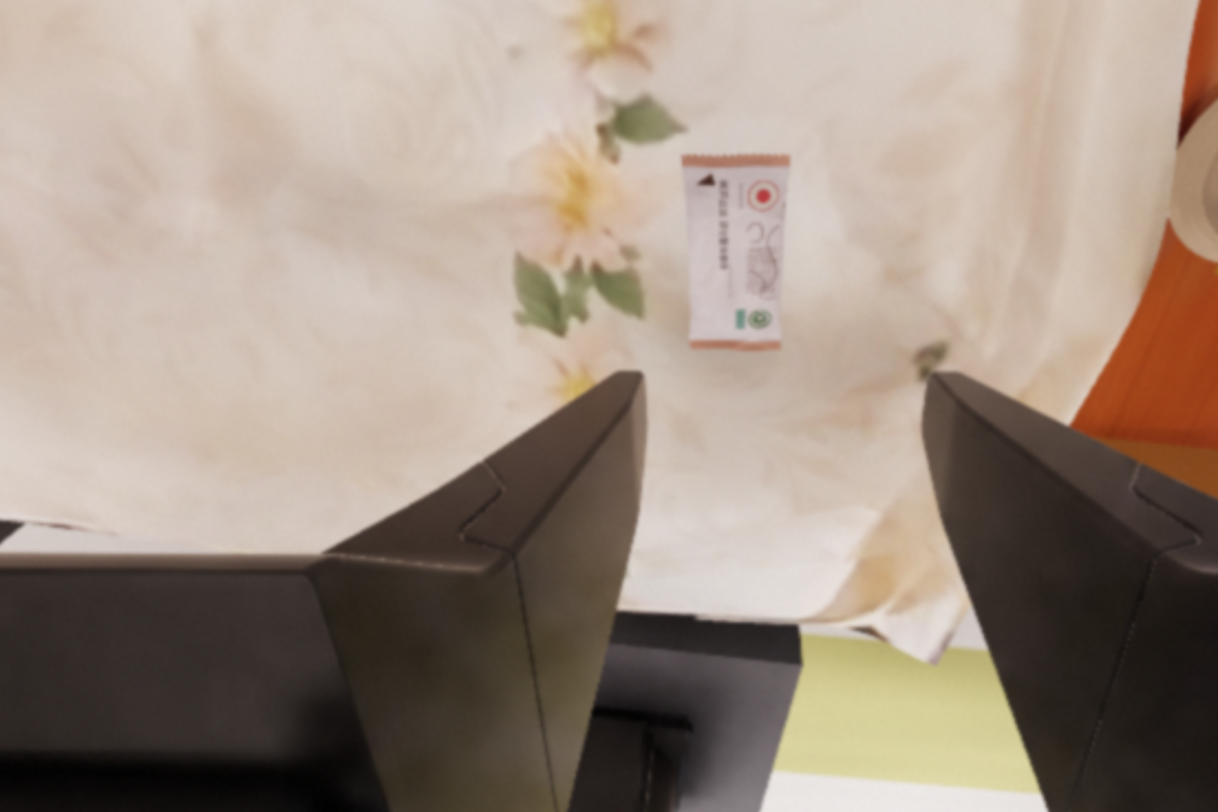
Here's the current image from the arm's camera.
Query: Roughly how long would you say the small white packet @ 729,265 is? Report lengths in centimeters. Tell me briefly.
Result: close to 5.5 cm
Query: Check whether the small white packet @ 729,265 measures more than 1 cm from side to side. Yes or no?
Result: yes
